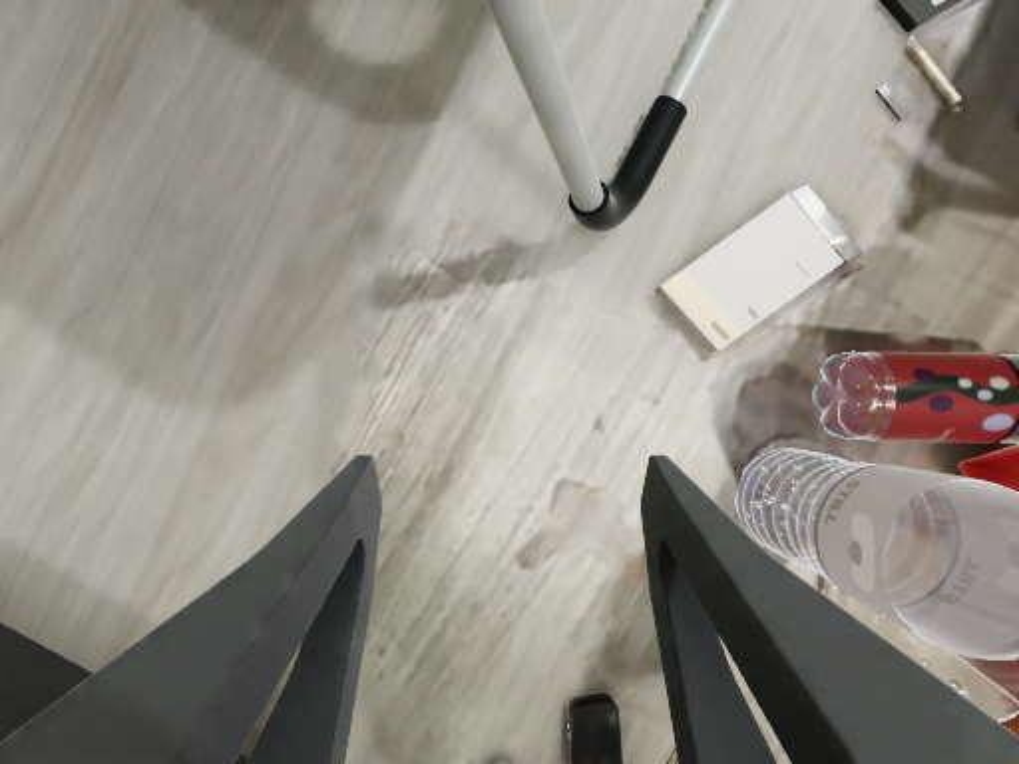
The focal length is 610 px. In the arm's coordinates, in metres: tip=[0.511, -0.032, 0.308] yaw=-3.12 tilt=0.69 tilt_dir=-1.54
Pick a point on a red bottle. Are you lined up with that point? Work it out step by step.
Red bottle: at (886, 390)
Where the gripper would land if lowered vertically: (511, 423)
Gap right in the picture: about 0.198 m
Gap up in the picture: about 0.021 m
Picture right, in the arm's axes = (cos(yaw), sin(yaw)) = (cos(-3.12), sin(-3.12)) = (-1.000, -0.022)
Picture up, in the arm's axes = (-sin(yaw), cos(yaw)) = (0.022, -1.000)
Move = gap right * picture right + gap up * picture up = 0.198 * (-1.000, -0.022) + 0.021 * (0.022, -1.000) = (-0.198, -0.025) m
Target = tip + move = (0.511, -0.032) + (-0.198, -0.025) = (0.313, -0.057) m
Length of the move = sqrt((-0.198)^2 + (-0.025)^2) = 0.200 m
Lined up (within 0.02 m)? 0.200 >= 0.02, so no
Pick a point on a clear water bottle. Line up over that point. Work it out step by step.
Clear water bottle: at (932, 585)
Where the gripper would land if lowered vertically: (511, 423)
Gap right in the picture: about 0.136 m
Gap up in the picture: about -0.045 m
Picture right, in the arm's axes = (cos(yaw), sin(yaw)) = (cos(-3.12), sin(-3.12)) = (-1.000, -0.022)
Picture up, in the arm's axes = (-sin(yaw), cos(yaw)) = (0.022, -1.000)
Move = gap right * picture right + gap up * picture up = 0.136 * (-1.000, -0.022) + (-0.045) * (0.022, -1.000) = (-0.137, 0.042) m
Target = tip + move = (0.511, -0.032) + (-0.137, 0.042) = (0.374, 0.010) m
Length of the move = sqrt((-0.137)^2 + 0.042^2) = 0.143 m
Lined up to begin with (within 0.02 m)? 0.143 >= 0.02, so no
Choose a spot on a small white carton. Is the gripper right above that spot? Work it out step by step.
Small white carton: at (785, 239)
Where the gripper would land if lowered vertically: (511, 423)
Gap right in the picture: about 0.159 m
Gap up in the picture: about 0.110 m
Picture right, in the arm's axes = (cos(yaw), sin(yaw)) = (cos(-3.12), sin(-3.12)) = (-1.000, -0.022)
Picture up, in the arm's axes = (-sin(yaw), cos(yaw)) = (0.022, -1.000)
Move = gap right * picture right + gap up * picture up = 0.159 * (-1.000, -0.022) + 0.110 * (0.022, -1.000) = (-0.157, -0.113) m
Target = tip + move = (0.511, -0.032) + (-0.157, -0.113) = (0.354, -0.145) m
Length of the move = sqrt((-0.157)^2 + (-0.113)^2) = 0.193 m
Lined up (within 0.02 m)? 0.193 >= 0.02, so no
